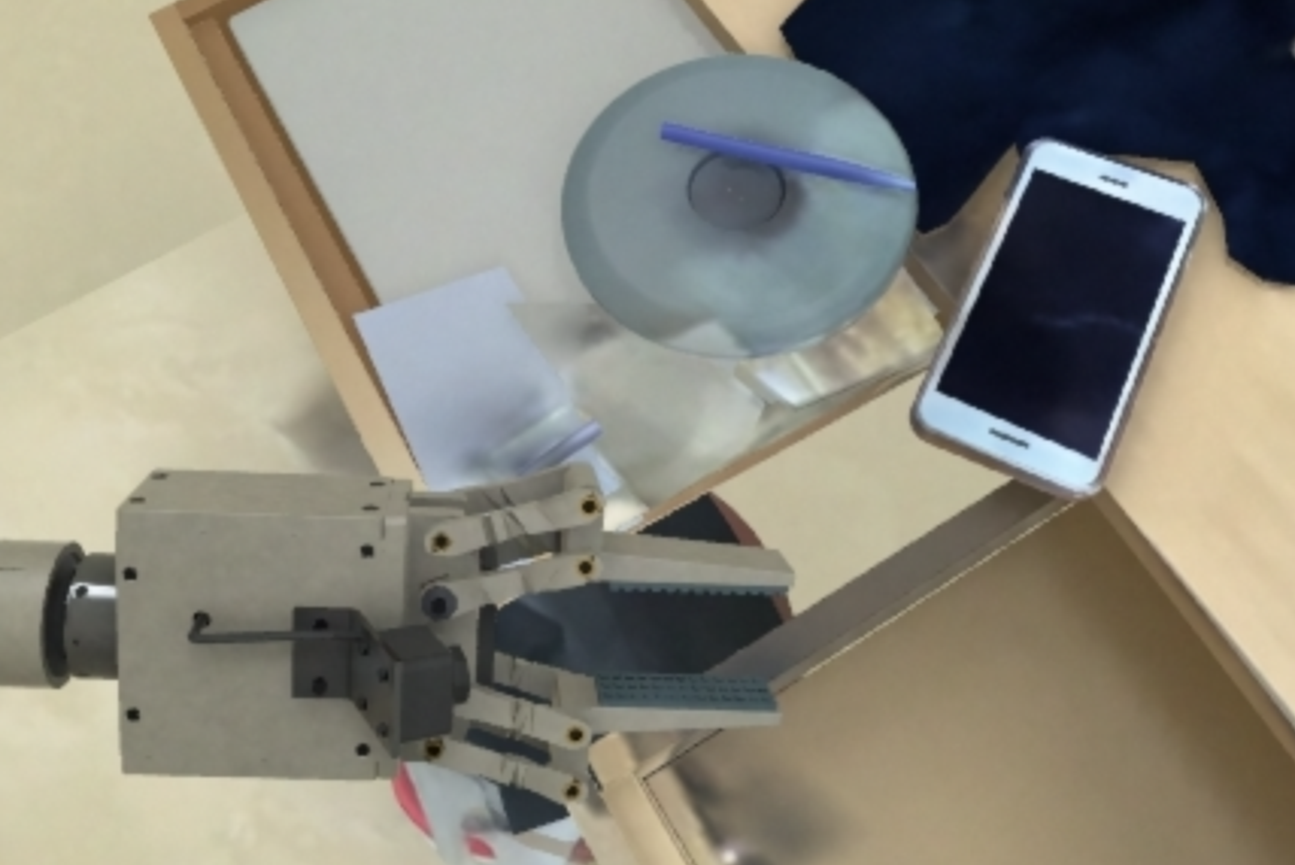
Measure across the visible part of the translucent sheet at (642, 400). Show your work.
Real span ~ 12.4 cm
Edge pixels: (529, 303), (718, 465)
Apparent span = sqrt((718 - 529)**2 + (465 - 303)**2) = 249 px
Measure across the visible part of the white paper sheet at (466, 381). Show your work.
Real span ~ 7.8 cm
Edge pixels: (394, 413), (539, 350)
Apparent span = sqrt((539 - 394)**2 + (413 - 350)**2) = 158 px
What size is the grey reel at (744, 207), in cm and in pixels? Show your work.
Real span ~ 16.9 cm
Edge pixels: (561, 207), (918, 207)
Apparent span = 918 - 561 = 357 px
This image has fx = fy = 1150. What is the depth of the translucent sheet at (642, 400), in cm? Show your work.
Depth = focal length * real span / apparent span = 1150 * 12.4 / 249 = 57.3 cm
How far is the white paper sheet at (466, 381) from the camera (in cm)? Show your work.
Depth = focal length * real span / apparent span = 1150 * 7.8 / 158 = 56.8 cm
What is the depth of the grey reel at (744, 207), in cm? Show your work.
Depth = focal length * real span / apparent span = 1150 * 16.9 / 357 = 54.4 cm
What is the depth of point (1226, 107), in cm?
53.8
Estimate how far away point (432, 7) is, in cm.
68.3
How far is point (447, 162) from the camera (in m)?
0.639
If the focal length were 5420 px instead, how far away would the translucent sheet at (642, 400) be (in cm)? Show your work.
Depth = focal length * real span / apparent span = 5420 * 12.4 / 249 = 269.9 cm
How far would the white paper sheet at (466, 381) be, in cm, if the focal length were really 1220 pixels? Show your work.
Depth = focal length * real span / apparent span = 1220 * 7.8 / 158 = 60.2 cm
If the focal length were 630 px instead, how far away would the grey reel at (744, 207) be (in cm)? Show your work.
Depth = focal length * real span / apparent span = 630 * 16.9 / 357 = 29.8 cm
